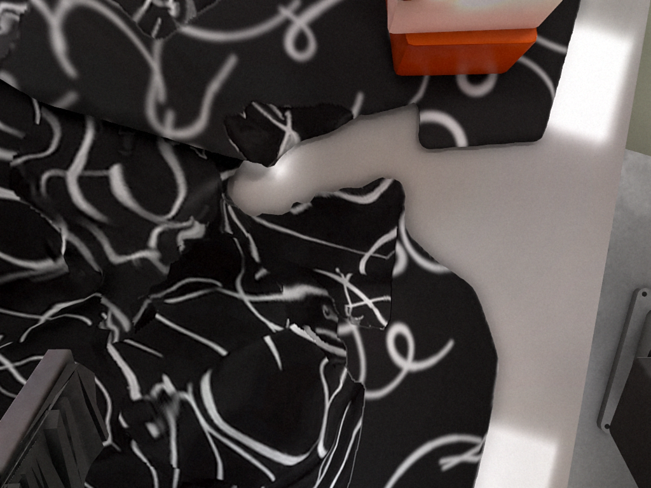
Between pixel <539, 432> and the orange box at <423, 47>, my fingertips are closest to the orange box at <423, 47>.
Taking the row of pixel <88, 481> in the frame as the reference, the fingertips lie above it.
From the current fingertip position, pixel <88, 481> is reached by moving 0.13 metres to the left, 0.20 metres down and 0.13 metres forward.
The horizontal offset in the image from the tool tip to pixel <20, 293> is 0.17 metres to the left.
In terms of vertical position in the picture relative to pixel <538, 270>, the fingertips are further down.
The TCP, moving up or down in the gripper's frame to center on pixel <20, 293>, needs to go 0.10 metres down.
